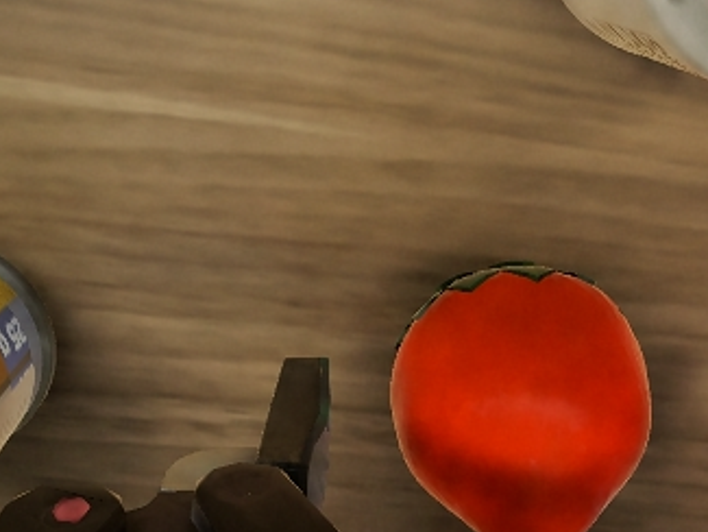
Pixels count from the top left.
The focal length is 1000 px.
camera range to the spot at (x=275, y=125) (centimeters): 17.9
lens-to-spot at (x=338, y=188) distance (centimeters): 18.3
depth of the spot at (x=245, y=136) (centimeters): 18.0
